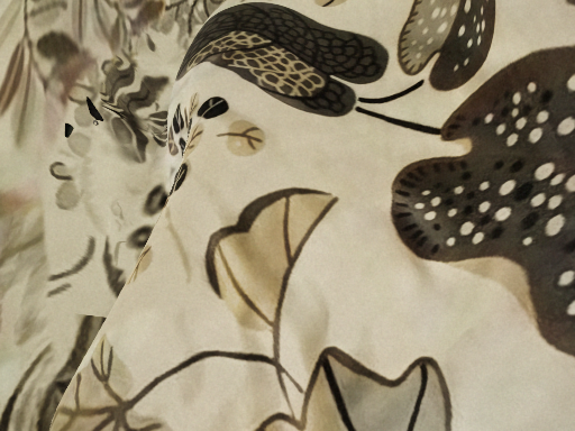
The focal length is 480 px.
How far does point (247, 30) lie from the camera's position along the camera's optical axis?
0.945 ft

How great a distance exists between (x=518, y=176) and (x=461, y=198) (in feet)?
0.083

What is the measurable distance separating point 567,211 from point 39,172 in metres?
0.278

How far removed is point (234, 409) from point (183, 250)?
0.066 m

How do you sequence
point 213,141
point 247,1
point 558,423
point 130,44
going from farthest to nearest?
1. point 130,44
2. point 247,1
3. point 213,141
4. point 558,423

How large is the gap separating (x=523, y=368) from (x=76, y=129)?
0.296 m

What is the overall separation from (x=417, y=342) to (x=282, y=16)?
0.748 ft

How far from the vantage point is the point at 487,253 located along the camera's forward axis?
0.173 m

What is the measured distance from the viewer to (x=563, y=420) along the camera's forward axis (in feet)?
0.364

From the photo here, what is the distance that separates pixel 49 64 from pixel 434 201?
9.72 inches

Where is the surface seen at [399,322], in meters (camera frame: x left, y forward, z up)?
(-0.043, 0.184, -0.041)

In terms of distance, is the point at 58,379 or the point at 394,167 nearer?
the point at 394,167

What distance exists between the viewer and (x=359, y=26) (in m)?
0.307

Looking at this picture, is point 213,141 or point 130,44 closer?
point 213,141

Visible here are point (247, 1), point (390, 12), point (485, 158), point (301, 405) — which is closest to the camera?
point (301, 405)

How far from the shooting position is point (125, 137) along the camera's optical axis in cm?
34.5

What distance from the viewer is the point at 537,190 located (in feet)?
0.559

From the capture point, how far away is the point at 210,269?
19.7 centimetres

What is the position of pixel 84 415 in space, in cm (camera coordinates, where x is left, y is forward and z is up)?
(7.9, 18.6, -7.8)

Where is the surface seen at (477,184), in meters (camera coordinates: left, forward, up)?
(-0.079, 0.199, 0.013)

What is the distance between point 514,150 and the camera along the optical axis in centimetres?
19.2

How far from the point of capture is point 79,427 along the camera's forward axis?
0.609 ft

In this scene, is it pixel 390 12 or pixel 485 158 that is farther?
pixel 390 12
